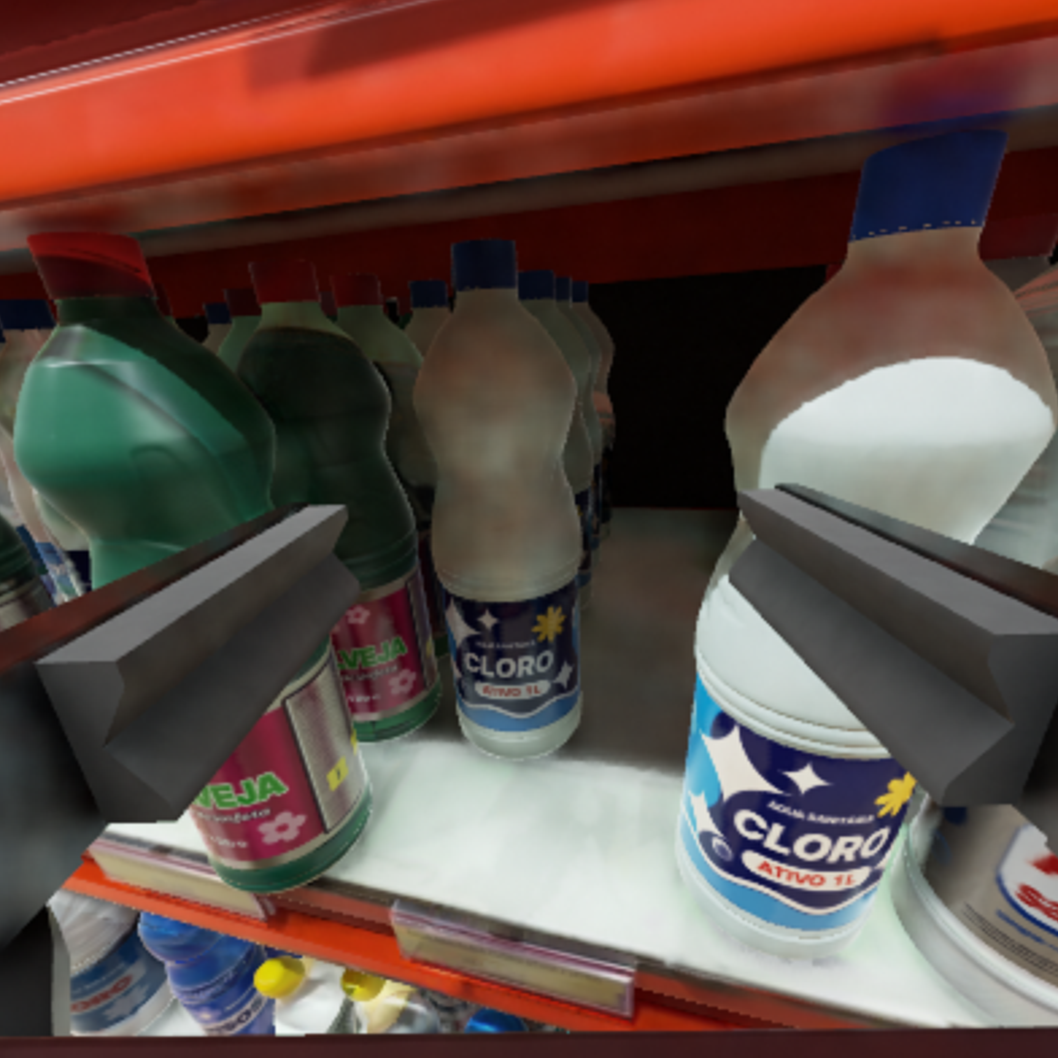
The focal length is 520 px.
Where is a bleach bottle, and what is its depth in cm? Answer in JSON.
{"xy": [476, 390], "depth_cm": 20.6}
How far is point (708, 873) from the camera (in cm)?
20.2
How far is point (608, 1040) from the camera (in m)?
0.017
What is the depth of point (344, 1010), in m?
0.454
